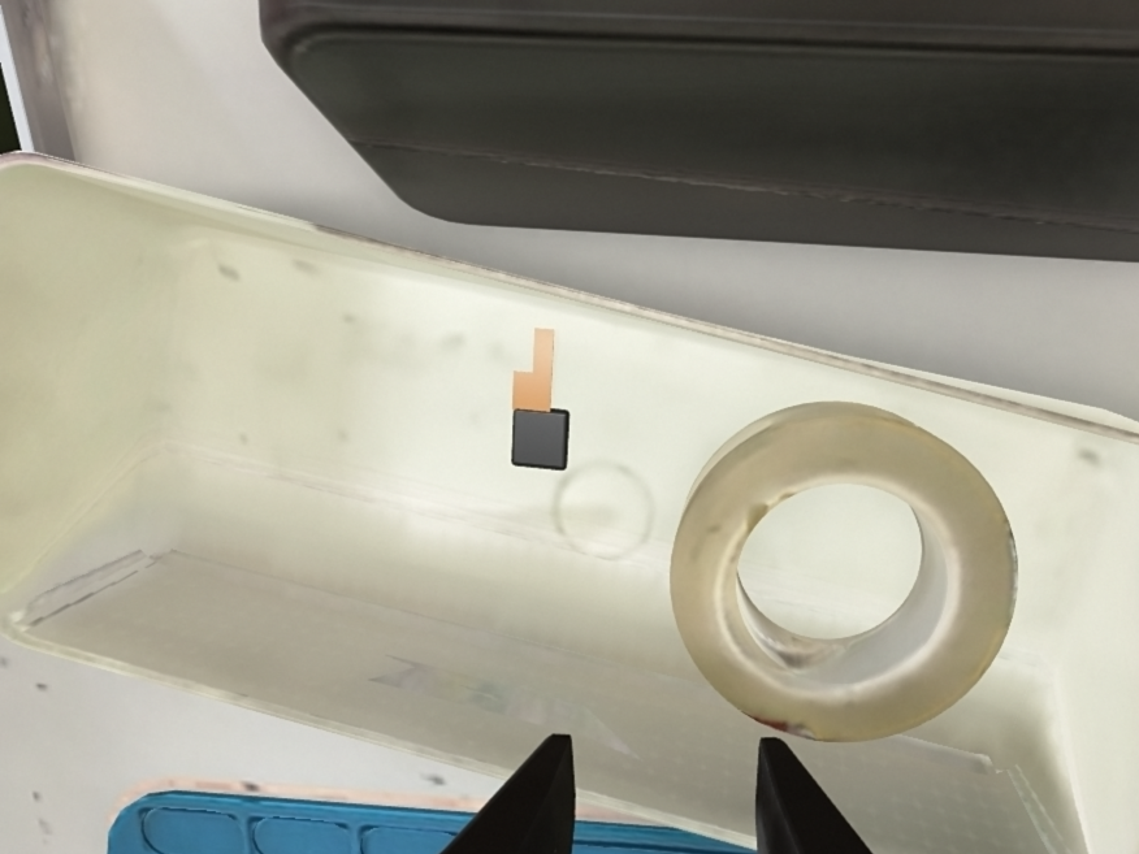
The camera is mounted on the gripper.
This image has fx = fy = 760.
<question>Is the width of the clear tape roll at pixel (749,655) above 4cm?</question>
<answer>yes</answer>
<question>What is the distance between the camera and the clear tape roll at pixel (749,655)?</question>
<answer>around 143mm</answer>
